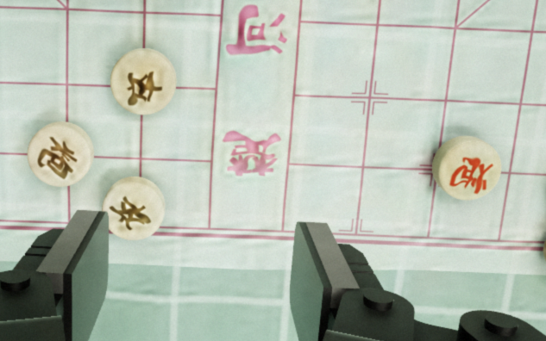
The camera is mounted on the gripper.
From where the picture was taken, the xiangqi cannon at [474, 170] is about 26.4 centimeters away.
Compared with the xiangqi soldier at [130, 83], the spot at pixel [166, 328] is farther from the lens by 4.4 centimeters.
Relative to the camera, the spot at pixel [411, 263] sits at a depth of 28.6 centimeters.
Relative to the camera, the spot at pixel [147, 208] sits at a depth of 25.6 centimeters.
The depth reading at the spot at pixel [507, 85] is 26.8 centimeters.
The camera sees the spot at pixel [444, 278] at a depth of 29.1 centimeters.
